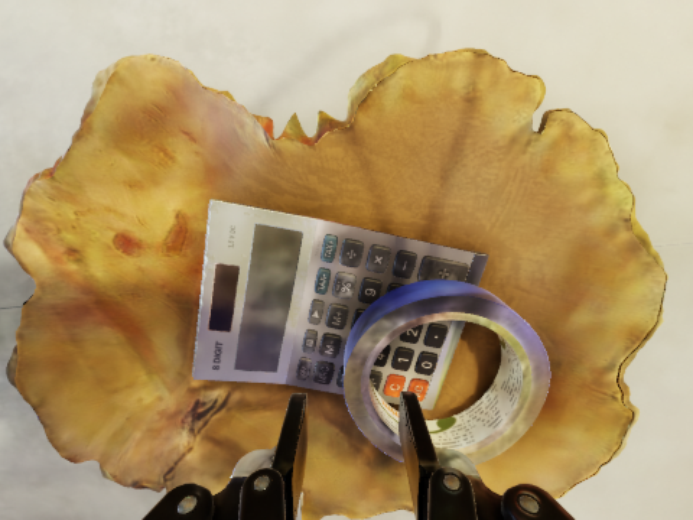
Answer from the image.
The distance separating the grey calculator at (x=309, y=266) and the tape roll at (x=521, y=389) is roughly 4.7in.
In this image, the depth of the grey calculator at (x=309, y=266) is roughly 6.4in.
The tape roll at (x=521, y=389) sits 5.9in from the camera.
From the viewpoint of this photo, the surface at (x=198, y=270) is 7.1in away.
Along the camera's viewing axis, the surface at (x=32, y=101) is 7.4in out.
